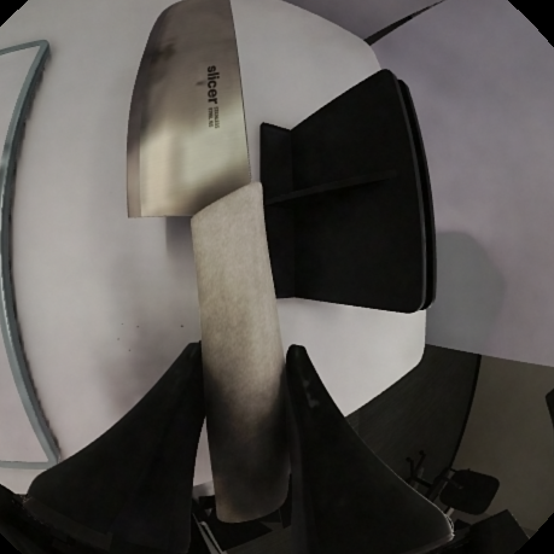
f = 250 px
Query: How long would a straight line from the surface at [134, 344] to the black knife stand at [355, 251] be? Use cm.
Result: 16.5 centimetres
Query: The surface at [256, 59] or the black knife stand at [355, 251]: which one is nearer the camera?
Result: the black knife stand at [355, 251]
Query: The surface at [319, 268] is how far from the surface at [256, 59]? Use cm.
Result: 23.0 centimetres
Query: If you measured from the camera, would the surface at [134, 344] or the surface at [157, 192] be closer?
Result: the surface at [157, 192]
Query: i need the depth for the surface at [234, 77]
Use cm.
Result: 8.4 centimetres
